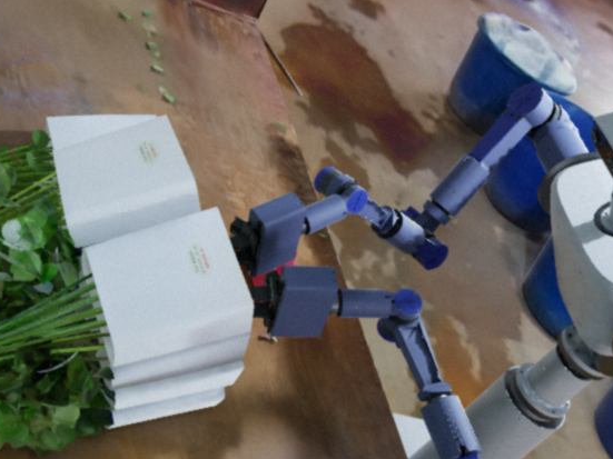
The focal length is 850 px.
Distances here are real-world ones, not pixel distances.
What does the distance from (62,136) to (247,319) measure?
0.594 metres

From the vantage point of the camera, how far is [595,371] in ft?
5.646

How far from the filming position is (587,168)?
159.0cm

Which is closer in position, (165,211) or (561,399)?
(165,211)

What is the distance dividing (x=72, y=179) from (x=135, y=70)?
2.623 ft

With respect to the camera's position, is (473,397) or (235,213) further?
(473,397)

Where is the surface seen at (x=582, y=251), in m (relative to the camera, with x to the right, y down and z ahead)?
(0.476, 0.038, 1.469)

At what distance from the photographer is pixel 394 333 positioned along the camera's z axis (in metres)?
1.411

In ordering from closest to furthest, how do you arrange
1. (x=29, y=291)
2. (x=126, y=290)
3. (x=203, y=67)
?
1. (x=126, y=290)
2. (x=29, y=291)
3. (x=203, y=67)

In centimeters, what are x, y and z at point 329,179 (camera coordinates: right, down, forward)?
(4.2, -9.1, 154.2)

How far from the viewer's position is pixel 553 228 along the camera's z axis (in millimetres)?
1620

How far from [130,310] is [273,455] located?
43.2 cm

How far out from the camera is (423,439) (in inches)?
92.26

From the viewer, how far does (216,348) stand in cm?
129.4

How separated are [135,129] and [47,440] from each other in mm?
529

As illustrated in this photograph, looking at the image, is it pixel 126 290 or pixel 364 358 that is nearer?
pixel 126 290

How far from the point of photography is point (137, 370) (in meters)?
1.255

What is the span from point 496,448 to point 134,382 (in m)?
0.942

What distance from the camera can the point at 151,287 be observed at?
1244 millimetres

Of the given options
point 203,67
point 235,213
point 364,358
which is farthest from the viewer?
point 203,67

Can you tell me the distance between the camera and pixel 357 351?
178.1 centimetres

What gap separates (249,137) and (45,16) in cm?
58.4

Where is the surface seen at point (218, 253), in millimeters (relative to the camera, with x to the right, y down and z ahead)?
(-134, 37, 1281)
